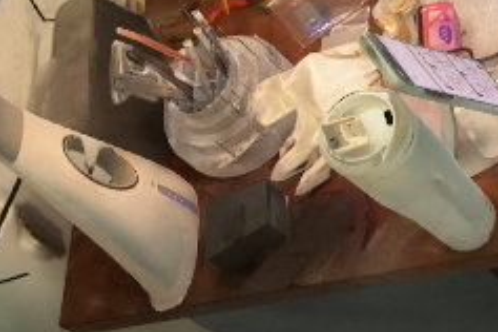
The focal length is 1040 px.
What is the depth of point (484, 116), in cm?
106.5
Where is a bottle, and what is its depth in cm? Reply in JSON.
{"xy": [438, 188], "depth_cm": 90.1}
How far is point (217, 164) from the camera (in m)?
1.171
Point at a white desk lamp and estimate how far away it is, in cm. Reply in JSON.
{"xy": [112, 204], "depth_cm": 105.5}
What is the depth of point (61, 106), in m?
1.206
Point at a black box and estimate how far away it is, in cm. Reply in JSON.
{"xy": [244, 225], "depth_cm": 109.0}
